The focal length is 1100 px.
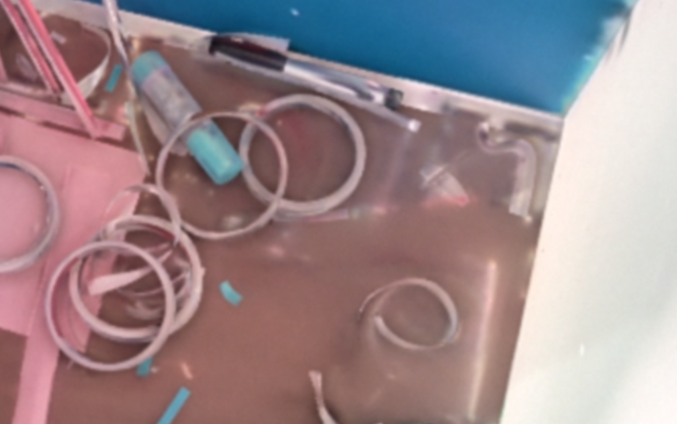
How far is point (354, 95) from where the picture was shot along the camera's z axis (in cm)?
80.7

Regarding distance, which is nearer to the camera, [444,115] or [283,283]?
[283,283]

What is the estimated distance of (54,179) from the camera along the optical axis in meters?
0.779

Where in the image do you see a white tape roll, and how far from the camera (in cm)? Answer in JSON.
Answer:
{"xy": [93, 246], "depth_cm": 73.3}

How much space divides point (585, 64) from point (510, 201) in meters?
0.109

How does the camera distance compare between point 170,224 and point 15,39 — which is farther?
point 15,39

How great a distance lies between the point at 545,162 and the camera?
81.1cm

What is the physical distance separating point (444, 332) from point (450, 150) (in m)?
0.136

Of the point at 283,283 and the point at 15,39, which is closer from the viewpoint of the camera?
the point at 283,283

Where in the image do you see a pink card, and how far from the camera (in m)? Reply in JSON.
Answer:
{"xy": [78, 160], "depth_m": 0.786}

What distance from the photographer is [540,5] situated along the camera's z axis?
0.700m

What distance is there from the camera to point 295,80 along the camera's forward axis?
0.817 metres

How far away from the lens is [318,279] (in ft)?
2.524

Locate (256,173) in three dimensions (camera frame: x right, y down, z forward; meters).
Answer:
(-0.059, -0.028, 0.794)

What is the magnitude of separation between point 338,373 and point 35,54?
30.6cm

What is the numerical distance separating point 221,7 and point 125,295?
0.216 m

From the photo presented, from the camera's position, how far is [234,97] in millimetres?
813

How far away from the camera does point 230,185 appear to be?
789 mm

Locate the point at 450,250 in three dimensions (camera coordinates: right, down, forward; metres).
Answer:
(0.079, 0.028, 0.783)
